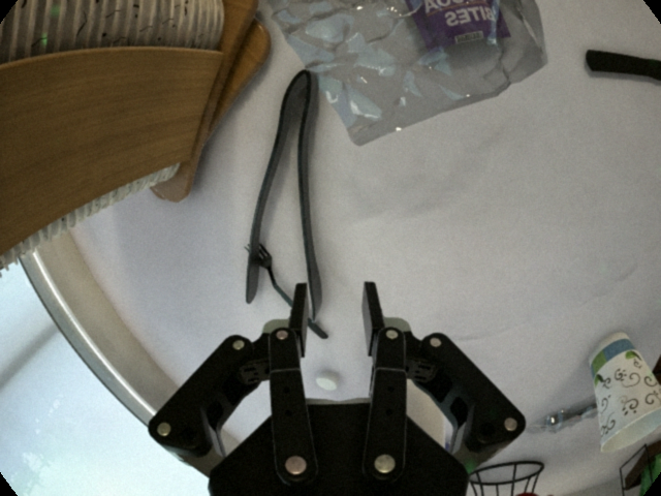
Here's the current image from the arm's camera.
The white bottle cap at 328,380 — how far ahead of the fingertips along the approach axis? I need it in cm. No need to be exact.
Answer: 7 centimetres.
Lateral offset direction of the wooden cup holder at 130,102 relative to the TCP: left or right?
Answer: Left.
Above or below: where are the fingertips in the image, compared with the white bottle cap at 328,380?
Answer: Above.
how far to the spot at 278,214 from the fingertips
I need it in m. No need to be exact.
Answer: 0.11 metres.
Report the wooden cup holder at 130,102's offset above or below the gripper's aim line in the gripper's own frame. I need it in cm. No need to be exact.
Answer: Up by 12 centimetres.
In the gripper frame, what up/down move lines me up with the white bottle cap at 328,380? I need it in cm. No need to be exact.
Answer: Down by 20 centimetres.
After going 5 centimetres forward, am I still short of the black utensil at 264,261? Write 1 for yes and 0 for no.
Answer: 1
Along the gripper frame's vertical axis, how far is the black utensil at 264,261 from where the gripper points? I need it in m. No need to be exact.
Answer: Down by 0.04 metres.
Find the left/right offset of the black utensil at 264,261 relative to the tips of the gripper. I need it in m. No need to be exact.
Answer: Left by 0.07 metres.
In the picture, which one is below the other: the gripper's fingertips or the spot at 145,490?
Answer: The spot at 145,490.
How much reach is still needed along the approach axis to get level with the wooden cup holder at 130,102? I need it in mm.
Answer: 18 millimetres.
